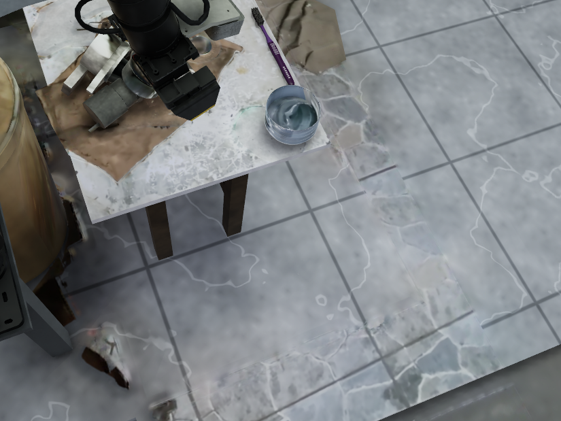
Operator: Check which of the round translucent container at 299,111 and pixel 259,381 is farther from the camera.
Options: pixel 259,381 | the round translucent container at 299,111
Robot: pixel 259,381
Operator: Between pixel 150,118 and the dark grey solenoid at 102,111, how far is it?
Options: 8 cm | 18 cm | 12 cm
Robot: 8 cm
Operator: Say the depth of the dark grey solenoid at 102,111.
Options: 42 cm | 90 cm | 20 cm
Robot: 90 cm
Operator: Going by depth from the camera, is the purple toothbrush at 278,57 the nearer one relative to pixel 553,377?
Options: No | Yes
Robot: Yes
Operator: depth from camera for pixel 336,24
Options: 91 cm | 49 cm | 172 cm | 322 cm
Robot: 172 cm
Operator: How far into the scene is pixel 424,83, counting from the camera?
Options: 246 cm | 536 cm | 363 cm | 166 cm
Robot: 166 cm
Operator: how far is it the purple toothbrush at 278,57 to the round translucent container at 299,111
Options: 14 cm | 9 cm | 6 cm
Robot: 14 cm
Operator: Give me the depth of pixel 508,413.
Options: 134 cm | 243 cm | 41 cm | 74 cm
Robot: 134 cm
